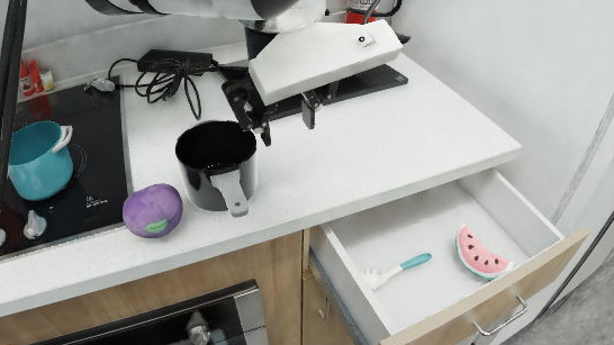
To fit around the black pot at pixel <214, 163>, the fingers should spread 106mm.
The camera is separated from the black pot at pixel <214, 163> by 606mm.
